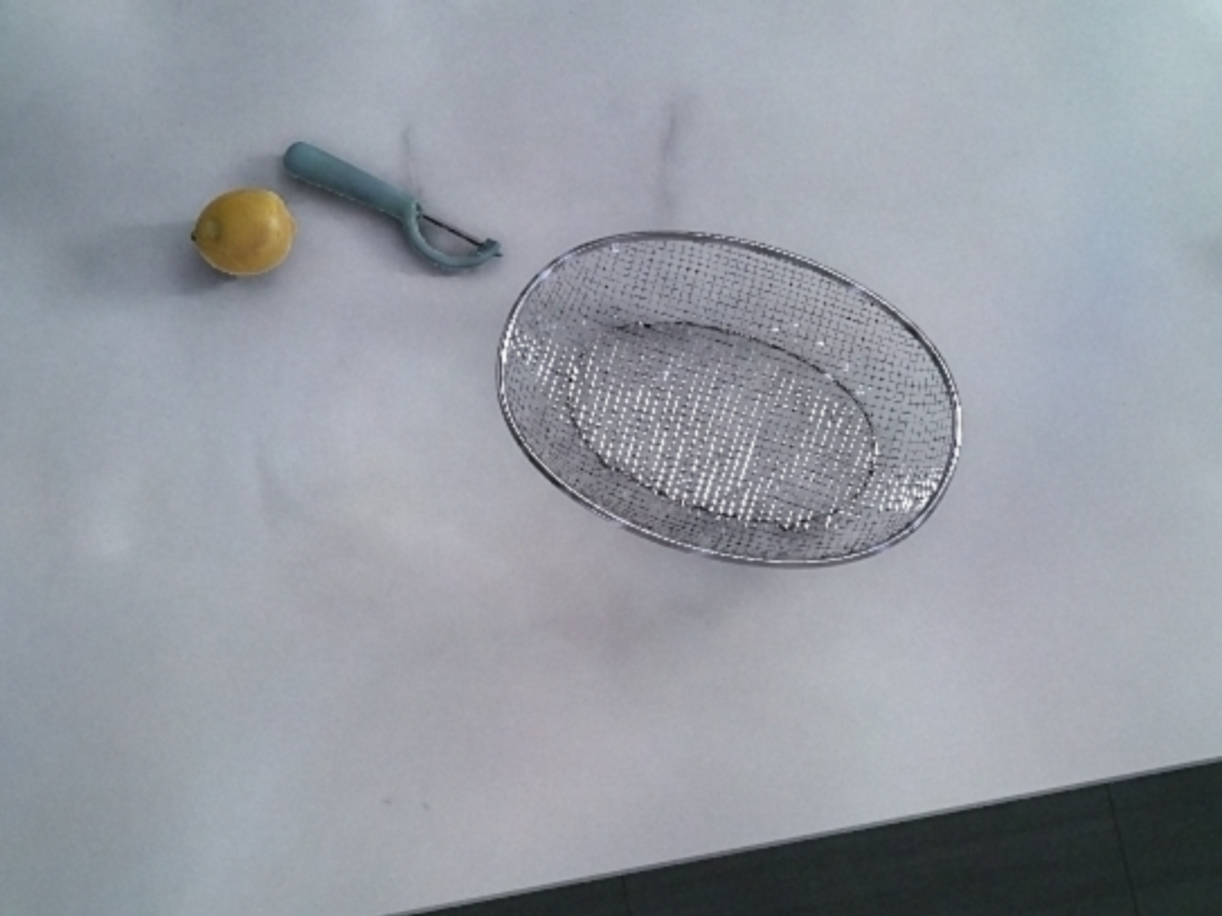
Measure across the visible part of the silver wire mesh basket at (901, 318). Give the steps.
Real size: about 22.0 cm
Edges: (685, 553), (772, 247)
Apparent size = sqrt((772 - 685)^2 + (553 - 247)^2) = 318 px
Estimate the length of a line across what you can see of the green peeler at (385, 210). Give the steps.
Real size: about 15.8 cm
Edges: (284, 156), (485, 263)
Apparent size = sqrt((485 - 284)^2 + (263 - 156)^2) = 228 px
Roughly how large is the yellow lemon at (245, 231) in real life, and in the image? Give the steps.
Real size: about 6.4 cm
Edges: (212, 265), (280, 198)
Apparent size = sqrt((280 - 212)^2 + (265 - 198)^2) = 95 px
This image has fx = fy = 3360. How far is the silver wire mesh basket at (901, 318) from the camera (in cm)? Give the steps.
Distance from the camera = focal length * real size / apparent size = 3360 * 22.0 / 318 = 232.5 cm
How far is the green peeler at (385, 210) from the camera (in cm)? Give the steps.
Distance from the camera = focal length * real size / apparent size = 3360 * 15.8 / 228 = 232.8 cm
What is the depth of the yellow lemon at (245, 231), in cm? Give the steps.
Distance from the camera = focal length * real size / apparent size = 3360 * 6.4 / 95 = 226.4 cm
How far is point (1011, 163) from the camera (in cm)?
230.7
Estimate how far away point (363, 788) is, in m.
2.194
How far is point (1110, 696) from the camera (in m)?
2.205
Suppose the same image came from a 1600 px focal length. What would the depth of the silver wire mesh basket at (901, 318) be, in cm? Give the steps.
Distance from the camera = focal length * real size / apparent size = 1600 * 22.0 / 318 = 110.7 cm
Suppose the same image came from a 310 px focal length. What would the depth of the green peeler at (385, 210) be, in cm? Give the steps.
Distance from the camera = focal length * real size / apparent size = 310 * 15.8 / 228 = 21.5 cm
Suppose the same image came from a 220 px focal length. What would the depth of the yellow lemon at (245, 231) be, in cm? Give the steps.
Distance from the camera = focal length * real size / apparent size = 220 * 6.4 / 95 = 14.8 cm
